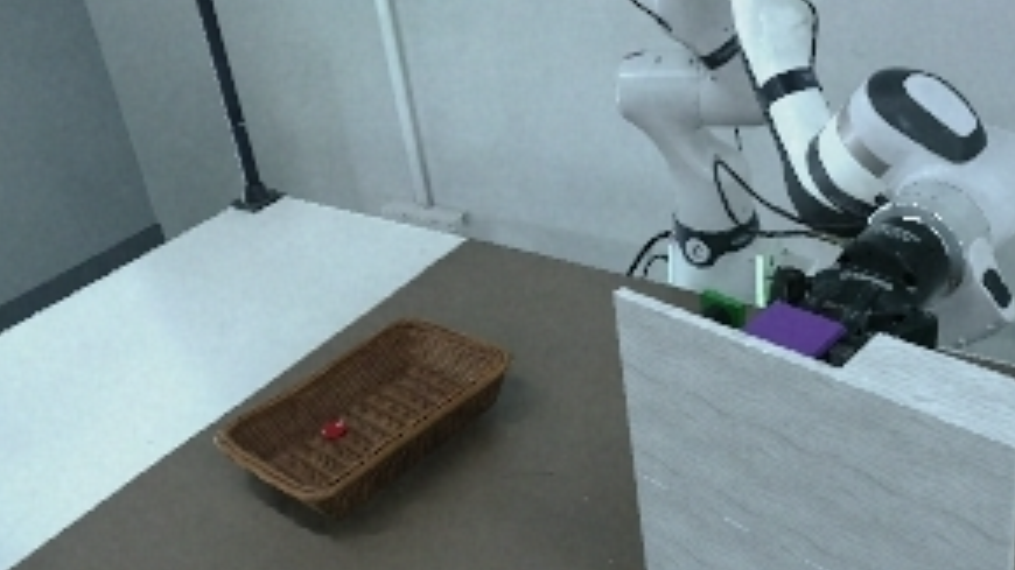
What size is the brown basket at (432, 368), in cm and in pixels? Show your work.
True size ≈ 29.3 cm
Edge pixels: (270, 482), (484, 339)
Size in the image = √((484 − 270)² + (482 − 339)²) = 257 px
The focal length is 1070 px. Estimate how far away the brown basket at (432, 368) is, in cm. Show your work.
Depth = focal length × true size / size in the image = 1070 × 29.3 / 257 = 122.0 cm
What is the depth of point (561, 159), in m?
2.286
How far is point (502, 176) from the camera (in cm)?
241.4
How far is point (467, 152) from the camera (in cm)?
244.6
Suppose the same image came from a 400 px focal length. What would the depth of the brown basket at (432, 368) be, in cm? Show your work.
Depth = focal length × true size / size in the image = 400 × 29.3 / 257 = 45.6 cm
